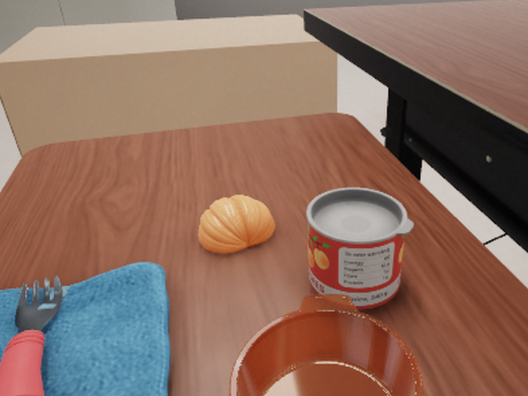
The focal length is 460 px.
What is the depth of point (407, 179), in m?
0.452
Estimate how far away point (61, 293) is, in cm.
29.0
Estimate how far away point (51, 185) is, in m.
0.442
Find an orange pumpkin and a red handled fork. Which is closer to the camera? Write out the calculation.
Orange pumpkin: pixel (246, 212), depth ≈ 35.0 cm
Red handled fork: pixel (20, 372), depth ≈ 21.9 cm
Compare the depths: 21.9 < 35.0
Answer: red handled fork
